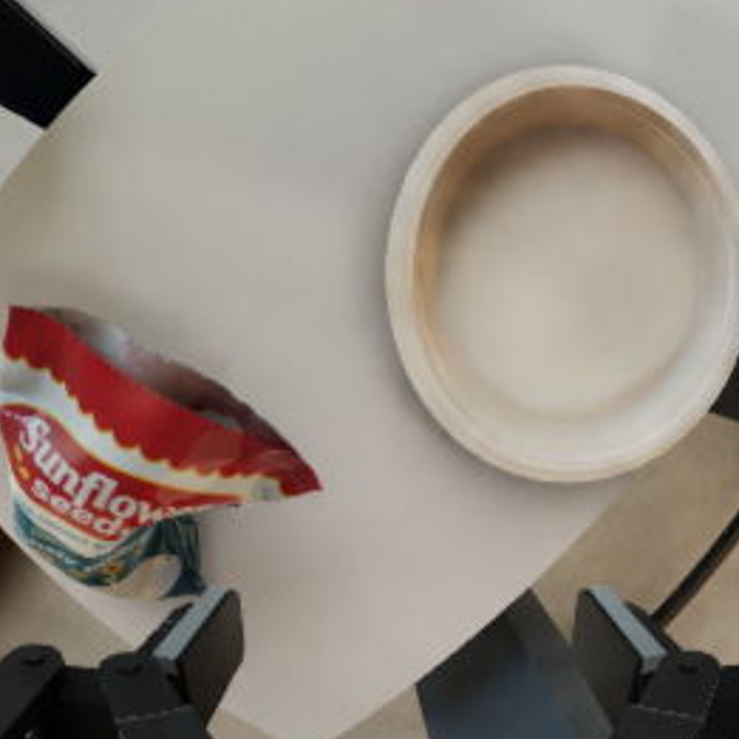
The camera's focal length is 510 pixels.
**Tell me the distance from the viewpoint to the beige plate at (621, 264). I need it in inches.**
10.0

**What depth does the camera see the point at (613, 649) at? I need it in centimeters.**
8.9

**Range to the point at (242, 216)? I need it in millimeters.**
239

